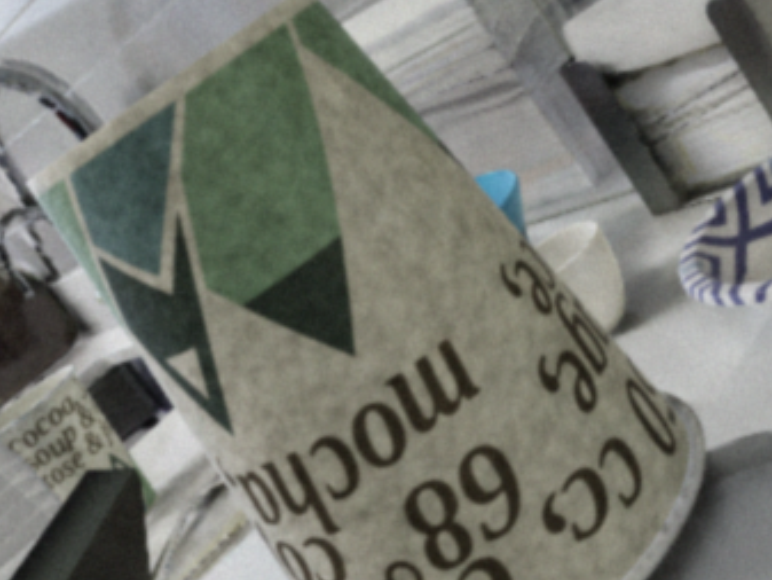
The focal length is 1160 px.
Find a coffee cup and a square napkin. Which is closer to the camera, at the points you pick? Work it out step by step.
Coffee cup: pixel (429, 544), depth ≈ 19.3 cm
Square napkin: pixel (631, 37), depth ≈ 65.7 cm
Depths: 19.3 < 65.7
Closer to the camera: coffee cup
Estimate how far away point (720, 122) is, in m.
0.673
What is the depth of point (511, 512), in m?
0.194
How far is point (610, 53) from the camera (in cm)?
67.3
